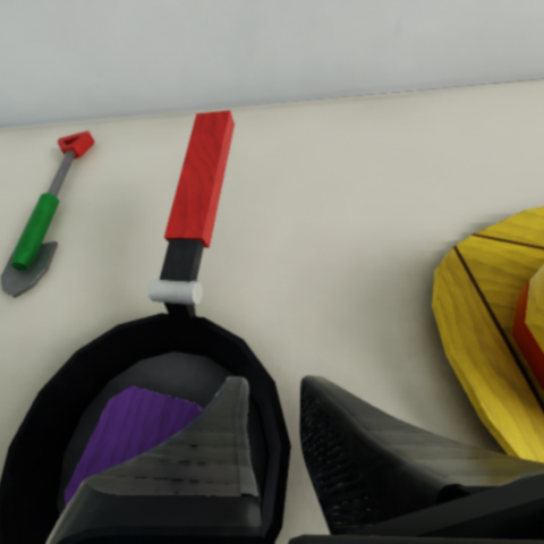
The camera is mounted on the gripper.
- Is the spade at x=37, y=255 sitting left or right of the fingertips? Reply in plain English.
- To reach the spade at x=37, y=255, the hand has to go left.
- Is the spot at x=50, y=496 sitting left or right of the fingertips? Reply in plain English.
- To reach the spot at x=50, y=496, the hand has to go left.
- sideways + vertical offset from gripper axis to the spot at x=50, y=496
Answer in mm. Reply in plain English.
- To line the gripper up with the spot at x=50, y=496 in its own frame, it should move 82 mm to the left and 44 mm down.
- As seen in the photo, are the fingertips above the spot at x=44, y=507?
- Yes.
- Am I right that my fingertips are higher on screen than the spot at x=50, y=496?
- Yes.
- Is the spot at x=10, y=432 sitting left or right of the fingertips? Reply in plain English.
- To reach the spot at x=10, y=432, the hand has to go left.
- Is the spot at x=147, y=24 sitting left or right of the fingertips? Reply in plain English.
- To reach the spot at x=147, y=24, the hand has to go left.
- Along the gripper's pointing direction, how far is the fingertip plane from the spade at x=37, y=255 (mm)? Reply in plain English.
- The remaining forward travel before the fingers are even with the spade at x=37, y=255 is 116 mm.
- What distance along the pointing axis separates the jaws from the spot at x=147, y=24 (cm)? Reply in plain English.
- Looking down the gripper's axis, the fingertips are behind the spot at x=147, y=24 by 17.2 cm.
